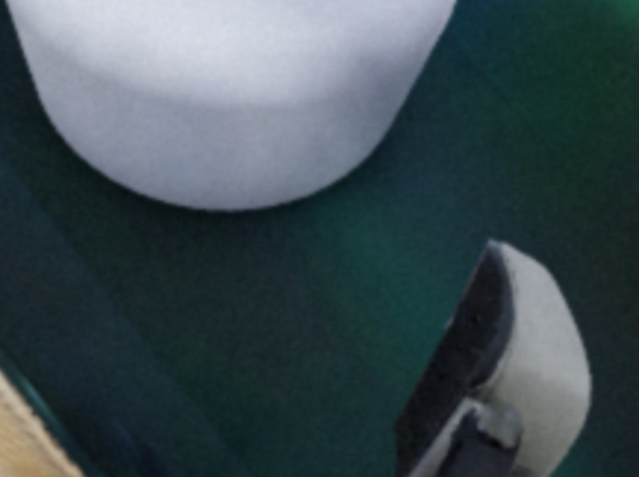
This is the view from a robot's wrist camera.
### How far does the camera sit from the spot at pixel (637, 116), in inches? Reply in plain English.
The spot at pixel (637, 116) is at a depth of 10.8 inches.

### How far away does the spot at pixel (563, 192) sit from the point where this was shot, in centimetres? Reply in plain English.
The spot at pixel (563, 192) appears at a camera distance of 25.0 centimetres.

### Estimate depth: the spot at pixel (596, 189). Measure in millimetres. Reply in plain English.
The z-distance from the camera to the spot at pixel (596, 189) is 255 millimetres.

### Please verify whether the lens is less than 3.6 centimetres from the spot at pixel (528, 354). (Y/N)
N.

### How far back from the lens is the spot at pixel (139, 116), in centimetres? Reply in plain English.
The distance between the lens and the spot at pixel (139, 116) is 15.4 centimetres.

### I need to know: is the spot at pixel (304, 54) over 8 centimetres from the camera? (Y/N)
Y.

